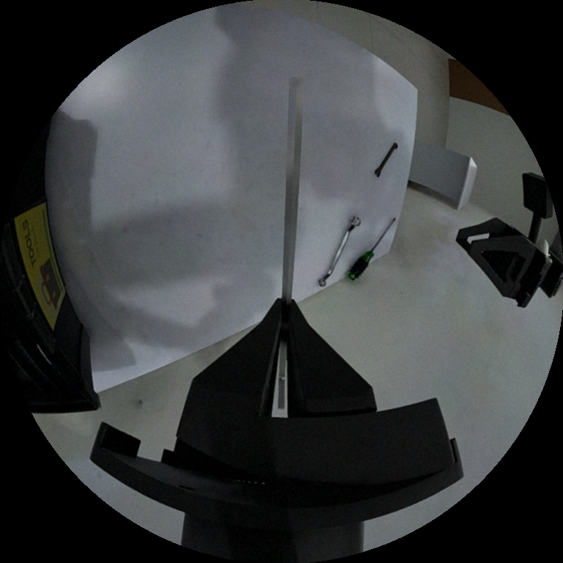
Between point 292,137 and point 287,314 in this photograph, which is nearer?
point 292,137

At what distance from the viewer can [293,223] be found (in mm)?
68

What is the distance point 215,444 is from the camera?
0.03 meters

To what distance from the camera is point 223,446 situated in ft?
0.10

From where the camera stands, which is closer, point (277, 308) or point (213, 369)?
point (213, 369)

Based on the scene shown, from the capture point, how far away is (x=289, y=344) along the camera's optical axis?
0.10 m

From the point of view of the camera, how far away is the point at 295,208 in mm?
64

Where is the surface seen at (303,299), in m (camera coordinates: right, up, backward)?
(0.055, -0.046, -0.495)

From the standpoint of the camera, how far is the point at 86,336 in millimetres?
194

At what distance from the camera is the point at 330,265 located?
467mm

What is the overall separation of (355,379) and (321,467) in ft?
0.08

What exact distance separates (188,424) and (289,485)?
0.086 feet

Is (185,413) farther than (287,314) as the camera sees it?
No

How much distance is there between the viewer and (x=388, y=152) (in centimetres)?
35.7

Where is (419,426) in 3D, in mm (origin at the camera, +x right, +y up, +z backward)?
(34, -36, -30)
